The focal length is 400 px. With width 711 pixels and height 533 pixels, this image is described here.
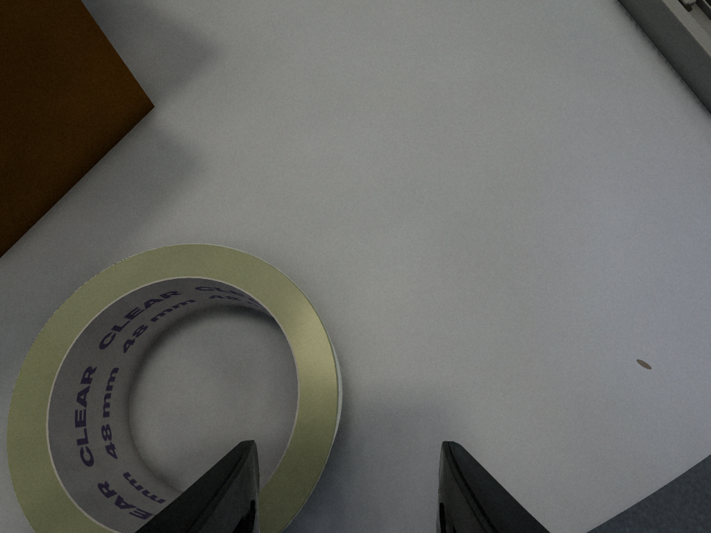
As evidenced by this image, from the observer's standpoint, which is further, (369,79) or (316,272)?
(369,79)

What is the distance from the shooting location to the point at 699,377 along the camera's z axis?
172mm

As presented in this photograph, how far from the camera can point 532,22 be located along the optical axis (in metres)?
0.230

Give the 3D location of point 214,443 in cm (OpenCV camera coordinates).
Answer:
(-5.8, 7.2, 16.2)

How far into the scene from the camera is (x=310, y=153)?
0.203m

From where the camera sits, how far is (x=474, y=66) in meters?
0.220

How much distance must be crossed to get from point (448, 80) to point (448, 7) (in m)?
0.053

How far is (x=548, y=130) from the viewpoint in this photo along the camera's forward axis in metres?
0.208

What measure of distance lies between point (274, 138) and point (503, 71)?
0.429 ft

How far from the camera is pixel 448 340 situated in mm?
176

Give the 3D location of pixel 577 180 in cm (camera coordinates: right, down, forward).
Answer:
(11.1, -4.3, 20.0)

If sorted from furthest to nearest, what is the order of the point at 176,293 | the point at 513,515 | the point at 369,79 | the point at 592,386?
the point at 369,79
the point at 592,386
the point at 176,293
the point at 513,515

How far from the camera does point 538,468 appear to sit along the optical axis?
0.161m

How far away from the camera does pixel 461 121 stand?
21.0cm

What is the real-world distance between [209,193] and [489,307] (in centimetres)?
14.4

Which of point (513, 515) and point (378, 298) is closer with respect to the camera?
point (513, 515)

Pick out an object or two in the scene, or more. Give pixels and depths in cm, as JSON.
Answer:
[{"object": "tape roll", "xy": [76, 447], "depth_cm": 12.9}]

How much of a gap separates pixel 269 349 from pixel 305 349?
51 mm
